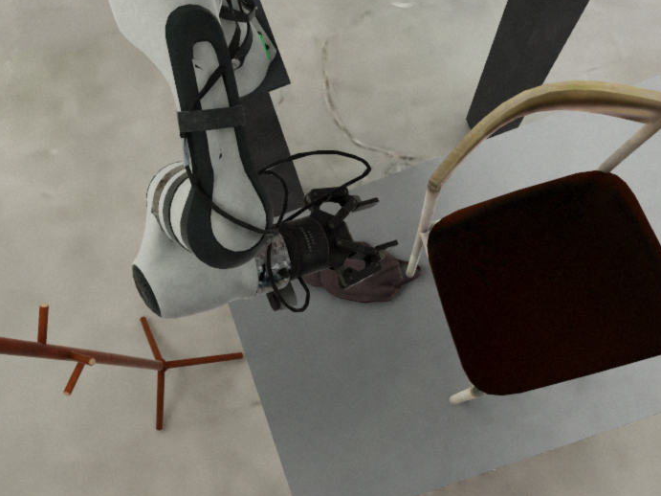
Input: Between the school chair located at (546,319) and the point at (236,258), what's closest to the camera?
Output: The point at (236,258).
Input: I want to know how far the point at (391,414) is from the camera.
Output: 5.0 ft.
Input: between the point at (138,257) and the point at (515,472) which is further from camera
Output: The point at (515,472).
